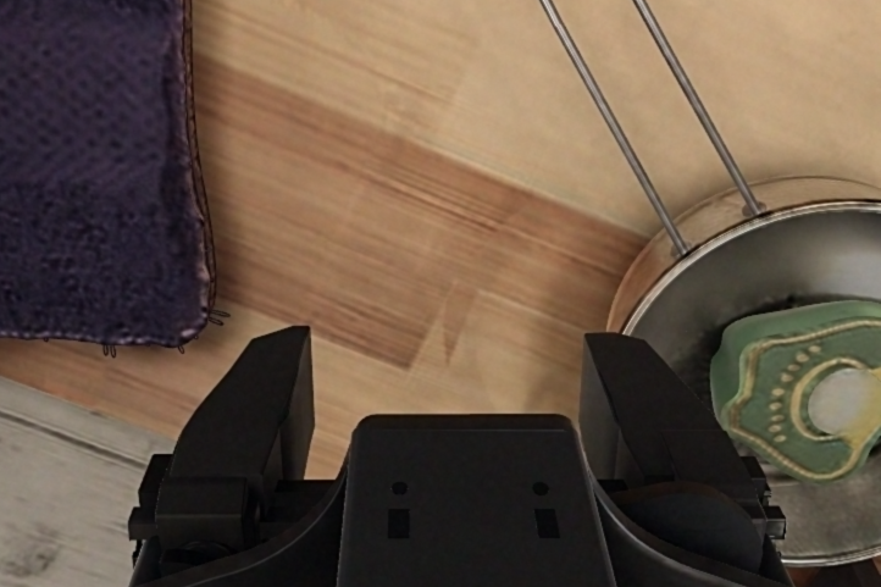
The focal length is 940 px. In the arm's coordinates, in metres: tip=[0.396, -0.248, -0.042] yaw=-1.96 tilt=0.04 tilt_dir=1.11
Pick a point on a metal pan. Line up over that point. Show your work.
Metal pan: pixel (793, 228)
Where the gripper would land: (447, 261)
Offset right in the image ≈ 0.083 m
Offset up in the image ≈ 0.011 m
Image right, in the arm's axes = (cos(yaw), sin(yaw)) = (cos(-1.96), sin(-1.96)) = (-0.379, -0.925)
Image up, in the arm's axes = (-sin(yaw), cos(yaw)) = (0.925, -0.379)
Move = offset right × image right + offset up × image up = 0.083 × (-0.379, -0.925) + 0.011 × (0.925, -0.379) = (-0.021, -0.081) m
Goal = tip + move = (0.396, -0.248) + (-0.021, -0.081) = (0.375, -0.329) m
Length of the move = √((-0.021)² + (-0.081)²) = 0.084 m
Lined up before moving (within 0.02 m)? 0.084 ≥ 0.02, so no
